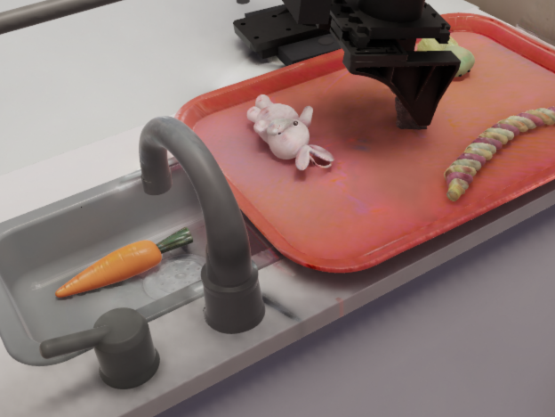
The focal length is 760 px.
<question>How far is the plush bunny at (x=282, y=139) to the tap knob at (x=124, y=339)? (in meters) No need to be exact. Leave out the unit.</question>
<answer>0.26</answer>
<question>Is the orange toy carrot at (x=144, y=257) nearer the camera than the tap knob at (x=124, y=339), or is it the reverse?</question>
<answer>tap knob</answer>
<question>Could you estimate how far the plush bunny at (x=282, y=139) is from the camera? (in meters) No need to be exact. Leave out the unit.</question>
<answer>0.68</answer>
